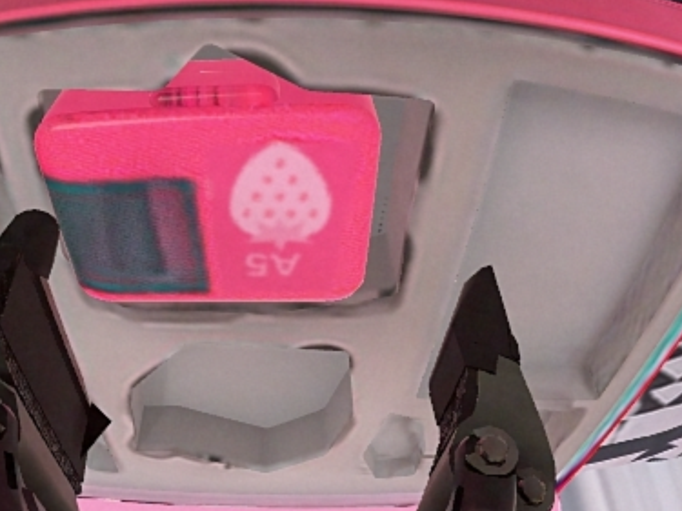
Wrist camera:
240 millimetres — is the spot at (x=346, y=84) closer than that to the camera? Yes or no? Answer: Yes
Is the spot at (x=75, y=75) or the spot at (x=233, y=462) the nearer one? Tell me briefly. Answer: the spot at (x=75, y=75)
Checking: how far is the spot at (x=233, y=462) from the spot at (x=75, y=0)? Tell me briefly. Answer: Best guess: 198 millimetres.
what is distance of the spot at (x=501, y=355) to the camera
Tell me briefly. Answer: The camera is 108 millimetres from the spot at (x=501, y=355).
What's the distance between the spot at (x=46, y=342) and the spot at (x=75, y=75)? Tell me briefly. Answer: About 60 millimetres, straight-line.
